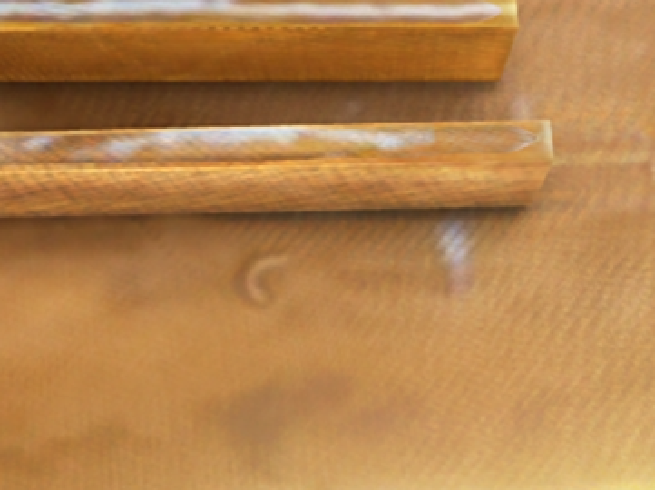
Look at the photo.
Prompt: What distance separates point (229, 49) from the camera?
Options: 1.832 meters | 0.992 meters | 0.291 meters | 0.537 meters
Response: 0.537 meters

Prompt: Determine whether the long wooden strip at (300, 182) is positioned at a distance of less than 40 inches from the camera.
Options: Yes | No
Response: Yes

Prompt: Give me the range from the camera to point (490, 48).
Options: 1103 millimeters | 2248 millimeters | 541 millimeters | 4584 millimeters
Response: 541 millimeters

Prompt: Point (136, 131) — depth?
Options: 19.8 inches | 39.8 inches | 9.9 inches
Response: 19.8 inches

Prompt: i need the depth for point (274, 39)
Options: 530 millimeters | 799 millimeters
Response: 530 millimeters

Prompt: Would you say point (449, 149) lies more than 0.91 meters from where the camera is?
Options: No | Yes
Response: No

